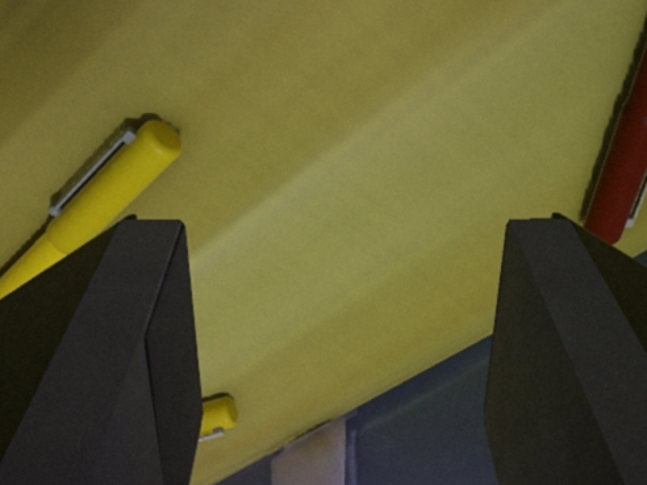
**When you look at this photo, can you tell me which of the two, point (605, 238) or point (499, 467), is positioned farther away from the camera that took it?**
point (605, 238)

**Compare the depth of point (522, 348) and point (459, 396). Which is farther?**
point (459, 396)

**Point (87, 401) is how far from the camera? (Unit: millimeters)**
approx. 56 millimeters

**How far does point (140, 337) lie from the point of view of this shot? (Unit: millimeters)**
approx. 62 millimeters

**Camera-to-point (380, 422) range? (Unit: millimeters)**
approx. 399 millimeters

